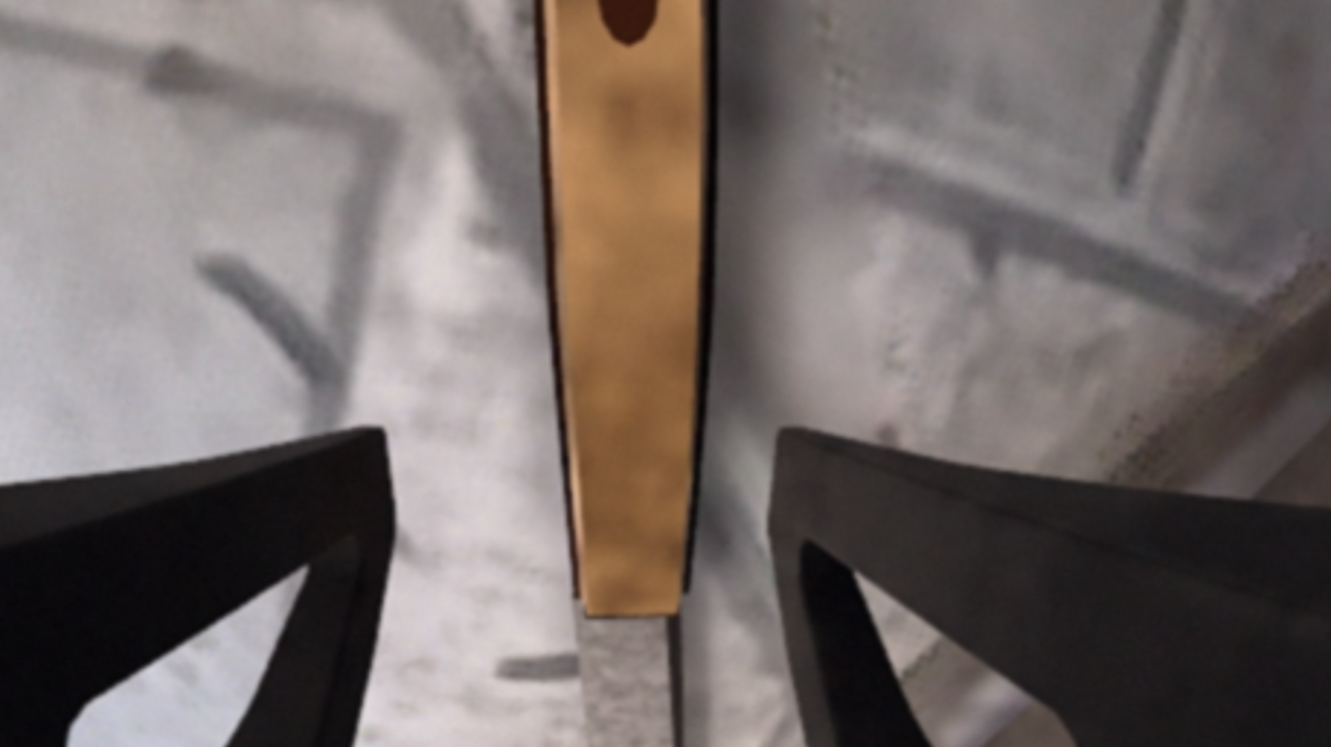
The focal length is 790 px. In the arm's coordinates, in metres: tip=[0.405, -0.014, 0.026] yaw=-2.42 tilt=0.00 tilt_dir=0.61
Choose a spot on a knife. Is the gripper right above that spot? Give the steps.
Knife: at (637, 18)
Where the gripper would land: (582, 443)
Error right in the picture ≈ 0.006 m
Error up in the picture ≈ 0.051 m
Picture right, in the arm's axes = (cos(yaw), sin(yaw)) = (cos(-2.42), sin(-2.42)) = (-0.751, -0.661)
Picture up, in the arm's axes = (-sin(yaw), cos(yaw)) = (0.661, -0.751)
Move = error right × picture right + error up × picture up = 0.006 × (-0.751, -0.661) + 0.051 × (0.661, -0.751) = (0.029, -0.042) m
Target = tip + move = (0.405, -0.014) + (0.029, -0.042) = (0.434, -0.056) m
Distance to move = √(0.029² + (-0.042)²) = 0.051 m
Lined up (within 0.02 m)? 0.051 ≥ 0.02, so no
